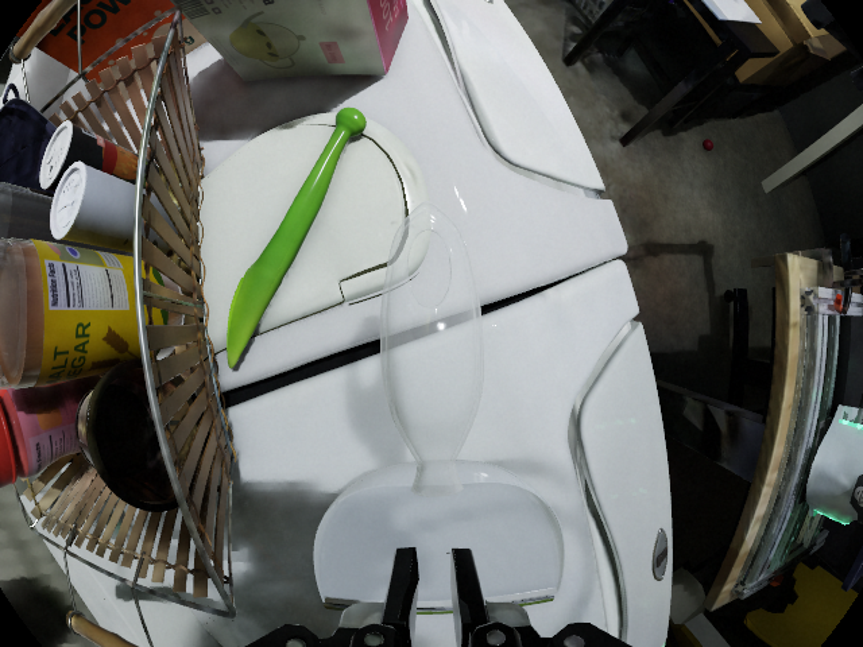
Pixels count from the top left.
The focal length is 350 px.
Which way and how far, on each of its three axes, should the hand travel to reach the green plastic utensil? (Unit: millimeters)

85 to the left, then 126 up, then 87 forward

Which way and how far, on each of its three axes, should the hand travel to reach the basket at (189, 169)? (Unit: millimeters)

153 to the left, then 181 up, then 70 forward

Which way and how far, on each of its three axes, should the hand travel to reach the white canister at (93, 206)? (Unit: millimeters)

167 to the left, then 143 up, then 9 forward

Which way and how far, on each of its three axes, should the hand travel to reach point (163, 37)? (Unit: millimeters)

152 to the left, then 247 up, then 11 forward

Which way and how far, on each of its three axes, should the hand travel to reach point (332, 186)? (Unit: millimeters)

61 to the left, then 166 up, then 97 forward

Which way and how far, on each of its three axes, should the hand travel to reach point (560, 384)? (Unit: millimeters)

86 to the right, then 40 up, then 124 forward

Should the end effector go left or right so it's aligned with the dustpan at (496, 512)?

right

